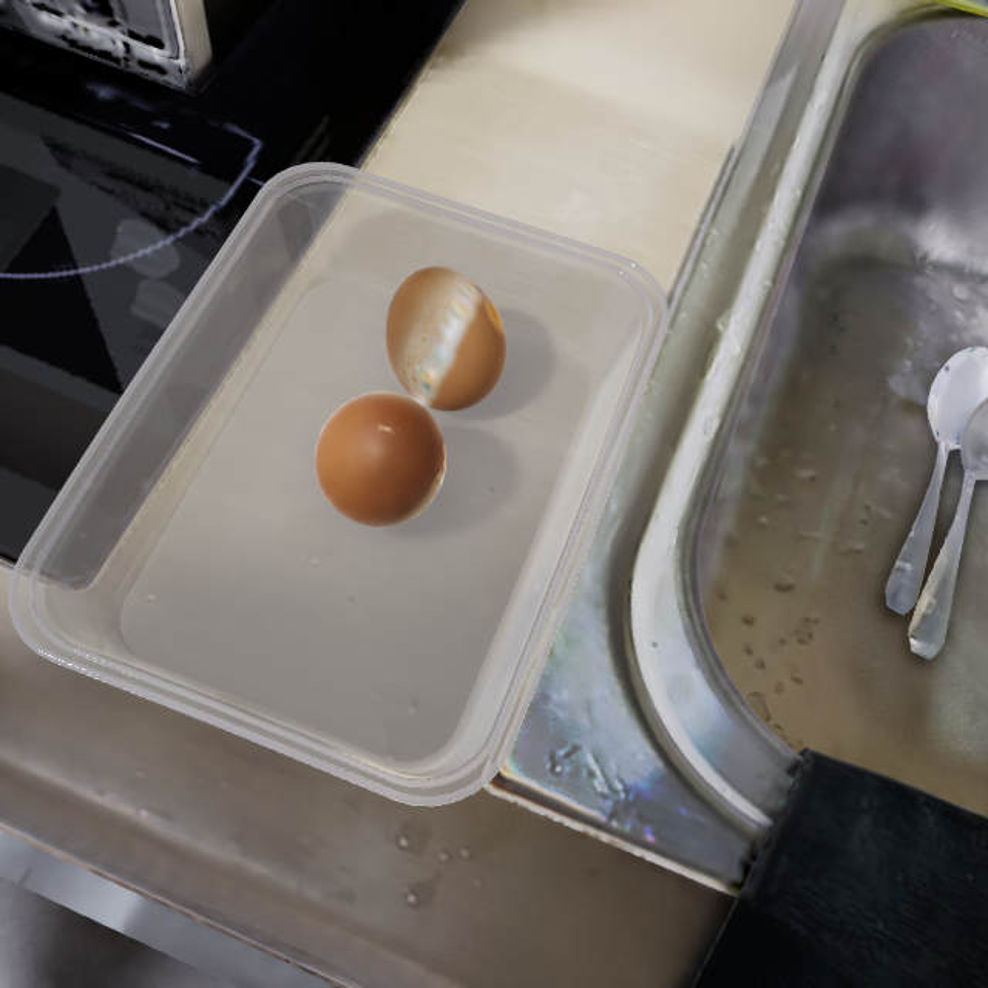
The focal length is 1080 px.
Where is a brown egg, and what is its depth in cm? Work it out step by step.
Position in the image: (374, 463)
Opposite edges: (380, 390), (380, 527)
Size in the image = 527 - 390 = 137 px
Physical size ≈ 4.5 cm
Distance from the camera = focal length · physical size / size in the image = 1080 · 4.5 / 137 = 35.5 cm
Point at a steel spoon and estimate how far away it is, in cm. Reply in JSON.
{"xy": [973, 451], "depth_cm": 59.9}
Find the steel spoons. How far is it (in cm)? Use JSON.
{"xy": [971, 389], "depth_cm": 61.1}
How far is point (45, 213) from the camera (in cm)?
42.3
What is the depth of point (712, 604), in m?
0.542
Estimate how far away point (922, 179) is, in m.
0.636
